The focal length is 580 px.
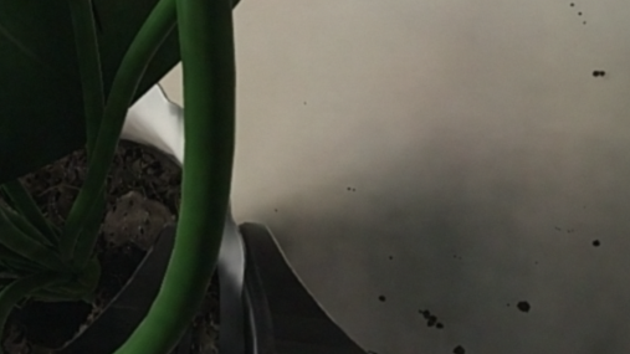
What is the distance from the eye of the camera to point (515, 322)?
0.20 m

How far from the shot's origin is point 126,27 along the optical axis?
10.3 centimetres

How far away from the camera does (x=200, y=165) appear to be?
0.03 m

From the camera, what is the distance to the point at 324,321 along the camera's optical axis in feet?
0.29

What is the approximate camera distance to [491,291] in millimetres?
199

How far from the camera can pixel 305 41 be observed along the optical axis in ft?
0.76

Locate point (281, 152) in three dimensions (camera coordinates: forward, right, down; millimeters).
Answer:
(226, -14, -10)

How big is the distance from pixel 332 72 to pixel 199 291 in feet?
0.64

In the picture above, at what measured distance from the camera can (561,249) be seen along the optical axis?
0.646 feet

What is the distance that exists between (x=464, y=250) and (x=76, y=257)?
0.13m

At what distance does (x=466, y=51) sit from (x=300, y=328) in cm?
15.7

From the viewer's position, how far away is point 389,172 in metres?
0.21

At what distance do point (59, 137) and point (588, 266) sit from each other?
0.535 feet

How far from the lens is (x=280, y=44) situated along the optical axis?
23.5 cm

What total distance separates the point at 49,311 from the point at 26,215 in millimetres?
63

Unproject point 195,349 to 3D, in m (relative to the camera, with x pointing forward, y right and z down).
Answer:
(0.134, -0.028, 0.040)

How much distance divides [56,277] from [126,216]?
29 millimetres

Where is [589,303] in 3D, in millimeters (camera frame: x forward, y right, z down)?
(192, 79, 36)
